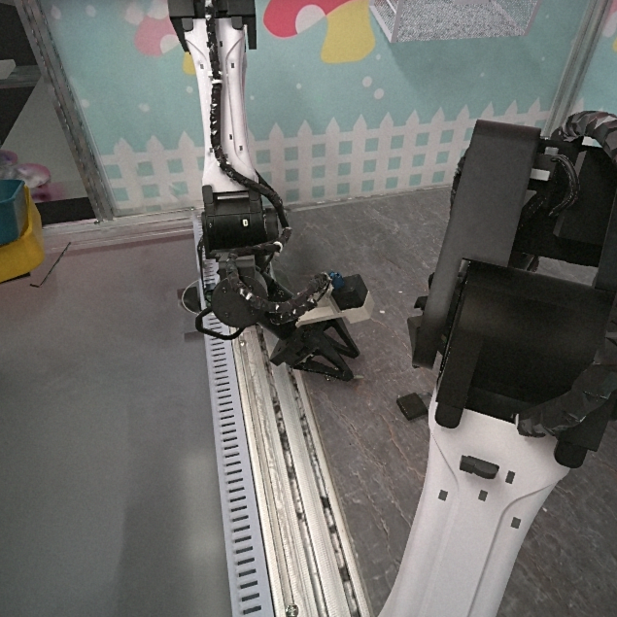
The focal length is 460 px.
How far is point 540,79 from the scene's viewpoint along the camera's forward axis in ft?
3.235

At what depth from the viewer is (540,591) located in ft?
1.471

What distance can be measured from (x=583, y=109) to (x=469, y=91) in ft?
0.869

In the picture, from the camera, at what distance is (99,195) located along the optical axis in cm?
90.1

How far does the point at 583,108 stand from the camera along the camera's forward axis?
3.264ft

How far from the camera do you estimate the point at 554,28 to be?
0.917 metres

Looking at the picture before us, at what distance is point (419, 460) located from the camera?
54.9cm

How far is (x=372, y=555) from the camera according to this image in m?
0.475

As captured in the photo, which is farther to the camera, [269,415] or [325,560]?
[269,415]

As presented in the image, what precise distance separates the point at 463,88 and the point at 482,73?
4.5 centimetres

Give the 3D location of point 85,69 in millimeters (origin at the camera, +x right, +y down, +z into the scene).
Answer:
(-378, -407, 778)

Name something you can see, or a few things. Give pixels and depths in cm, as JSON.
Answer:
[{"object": "black padlock", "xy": [411, 411], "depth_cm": 58.4}]

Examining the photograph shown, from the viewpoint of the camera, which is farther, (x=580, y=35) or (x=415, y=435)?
(x=580, y=35)

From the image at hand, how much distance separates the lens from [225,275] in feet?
1.516

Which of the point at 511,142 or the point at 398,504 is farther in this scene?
the point at 398,504

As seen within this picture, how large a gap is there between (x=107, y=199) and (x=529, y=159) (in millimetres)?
900

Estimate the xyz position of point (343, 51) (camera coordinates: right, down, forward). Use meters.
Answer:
(0.066, -0.484, 0.854)

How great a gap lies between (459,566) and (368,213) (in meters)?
0.796
